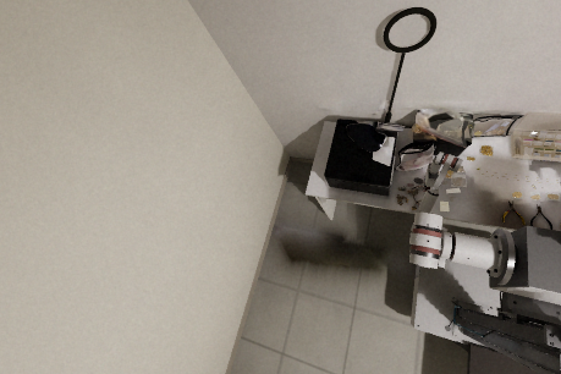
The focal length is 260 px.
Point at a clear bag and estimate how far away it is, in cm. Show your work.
Location: (449, 132)
Edges: (429, 122), (466, 134)
Span in pixels = sqrt((466 - 429)**2 + (134 - 122)**2) = 39 px
Physical span ~ 18.3 cm
Depth = focal length * physical span / span in pixels = 260 * 18.3 / 39 = 122.0 cm
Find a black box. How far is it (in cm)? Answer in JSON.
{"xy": [352, 160], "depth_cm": 141.7}
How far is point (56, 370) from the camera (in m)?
0.878
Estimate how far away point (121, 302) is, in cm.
106.7
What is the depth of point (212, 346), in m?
1.725
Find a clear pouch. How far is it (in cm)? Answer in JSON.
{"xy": [501, 122], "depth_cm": 133.0}
